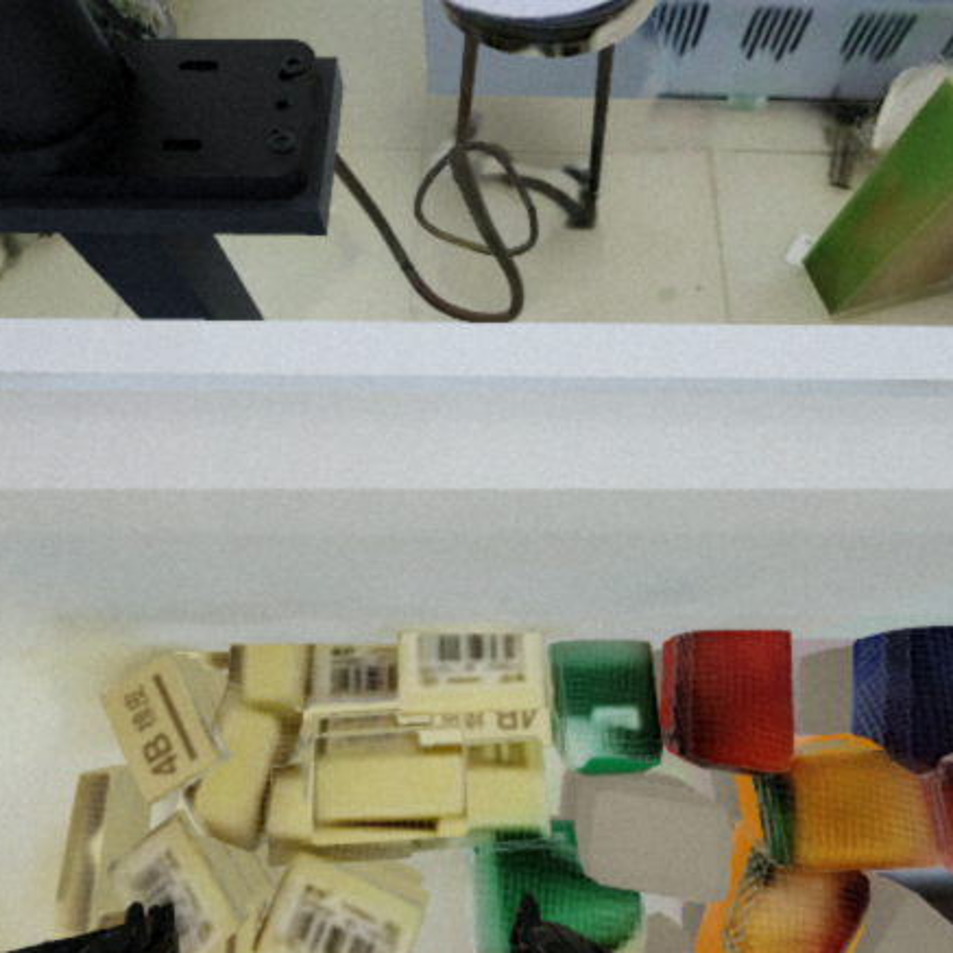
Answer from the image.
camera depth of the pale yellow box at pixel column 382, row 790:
11.4 cm
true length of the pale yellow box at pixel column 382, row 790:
3.2 cm
